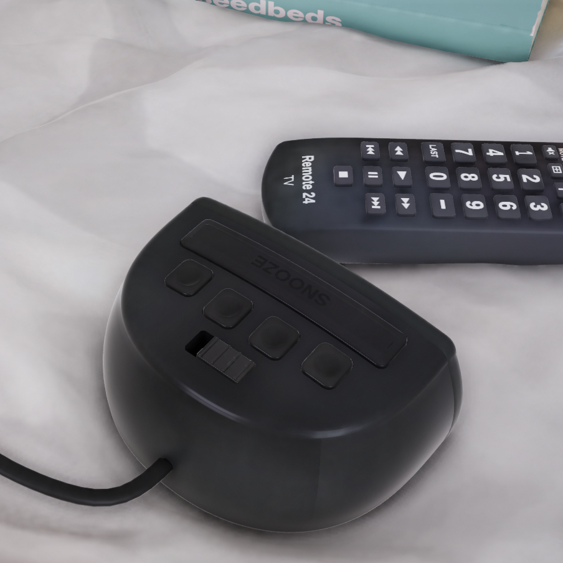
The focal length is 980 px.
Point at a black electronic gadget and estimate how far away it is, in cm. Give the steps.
Pixel: (223, 299)
Endpoints: (118, 291), (413, 475)
Span in the image = √((413 - 118)² + (475 - 291)²) = 348 px
Real span ≈ 9.2 cm
Distance = focal length × real span / span in the image = 980 × 9.2 / 348 = 25.9 cm
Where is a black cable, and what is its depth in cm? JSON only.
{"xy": [52, 487], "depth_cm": 24.3}
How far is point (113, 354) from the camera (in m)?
0.263
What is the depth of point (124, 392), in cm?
26.0
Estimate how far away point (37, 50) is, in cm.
39.8
